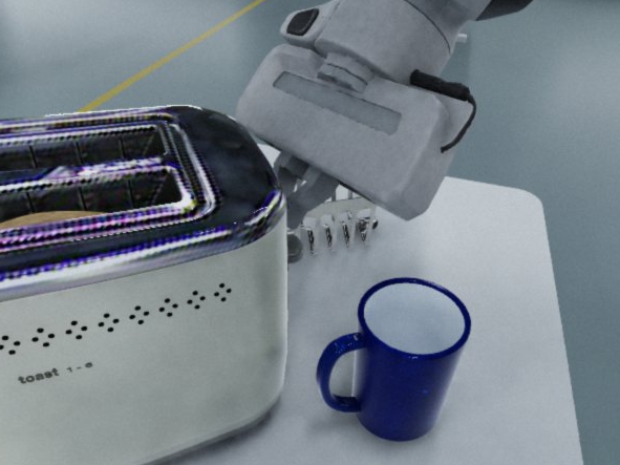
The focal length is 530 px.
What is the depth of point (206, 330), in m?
0.281
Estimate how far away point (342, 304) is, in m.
0.483
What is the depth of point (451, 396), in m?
0.414
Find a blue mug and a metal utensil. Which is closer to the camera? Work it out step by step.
Blue mug: pixel (406, 314), depth ~ 39.0 cm
Metal utensil: pixel (366, 227), depth ~ 56.3 cm
Comparison: 39.0 < 56.3
Closer: blue mug
